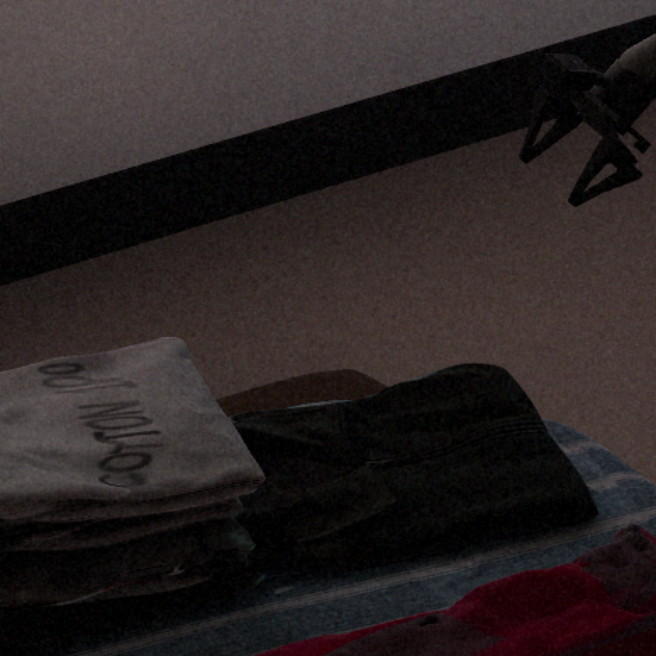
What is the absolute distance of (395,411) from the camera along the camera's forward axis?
3586 mm

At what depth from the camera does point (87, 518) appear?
3.270m

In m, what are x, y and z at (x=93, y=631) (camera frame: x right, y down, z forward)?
(-0.215, 0.278, 3.302)

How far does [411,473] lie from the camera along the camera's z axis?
11.446 ft

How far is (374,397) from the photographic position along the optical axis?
3609 millimetres

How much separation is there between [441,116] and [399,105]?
78mm

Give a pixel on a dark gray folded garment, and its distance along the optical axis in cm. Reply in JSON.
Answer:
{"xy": [41, 583], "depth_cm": 327.3}

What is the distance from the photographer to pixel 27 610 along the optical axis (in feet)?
10.788

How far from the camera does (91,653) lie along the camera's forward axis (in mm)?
3287

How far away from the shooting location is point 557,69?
3724 mm

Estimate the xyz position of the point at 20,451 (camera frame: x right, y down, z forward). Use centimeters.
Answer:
(-28.4, 11.4, 333.2)

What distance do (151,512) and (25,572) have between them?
127 mm

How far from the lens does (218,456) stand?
3.317 m

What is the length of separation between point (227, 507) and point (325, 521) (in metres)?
0.124

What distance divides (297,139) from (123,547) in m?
1.929

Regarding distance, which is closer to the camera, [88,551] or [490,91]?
[88,551]

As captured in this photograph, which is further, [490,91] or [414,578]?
[490,91]

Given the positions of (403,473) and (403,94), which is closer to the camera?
(403,473)
